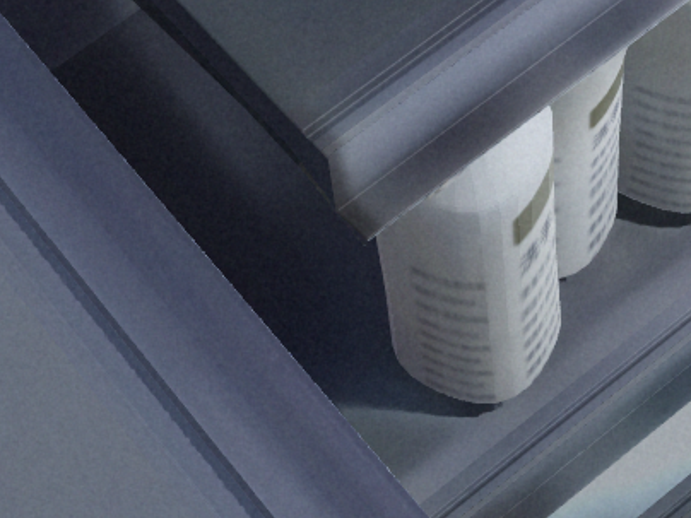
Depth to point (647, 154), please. That's 99.3 cm.
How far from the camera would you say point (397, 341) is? Point (397, 341) sits about 97.4 cm away.
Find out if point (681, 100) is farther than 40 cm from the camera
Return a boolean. true
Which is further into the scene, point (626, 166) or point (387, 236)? It would be point (626, 166).
